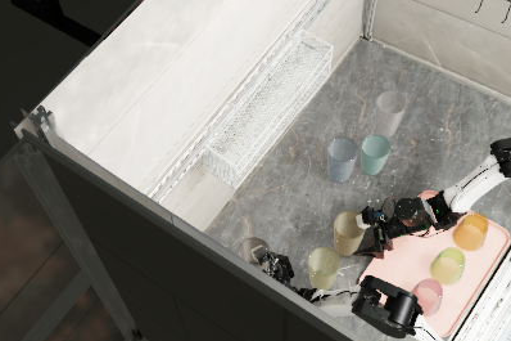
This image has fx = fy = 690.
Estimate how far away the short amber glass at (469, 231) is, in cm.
194.6
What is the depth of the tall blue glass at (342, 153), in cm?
210.0
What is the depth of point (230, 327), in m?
1.234
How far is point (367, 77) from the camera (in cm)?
222.3
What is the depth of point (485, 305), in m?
1.846
